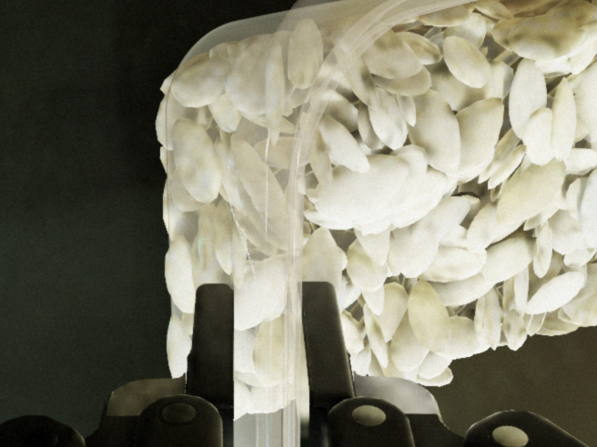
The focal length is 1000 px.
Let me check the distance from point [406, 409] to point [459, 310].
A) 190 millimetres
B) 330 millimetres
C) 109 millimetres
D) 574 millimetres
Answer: C
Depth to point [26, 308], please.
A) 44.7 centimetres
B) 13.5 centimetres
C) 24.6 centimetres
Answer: C
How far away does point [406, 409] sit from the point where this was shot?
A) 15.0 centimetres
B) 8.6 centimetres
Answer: A
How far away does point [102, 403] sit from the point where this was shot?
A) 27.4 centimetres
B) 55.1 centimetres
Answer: A
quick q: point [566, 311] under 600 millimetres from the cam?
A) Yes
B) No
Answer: A
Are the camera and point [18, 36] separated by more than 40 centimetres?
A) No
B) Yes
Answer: A
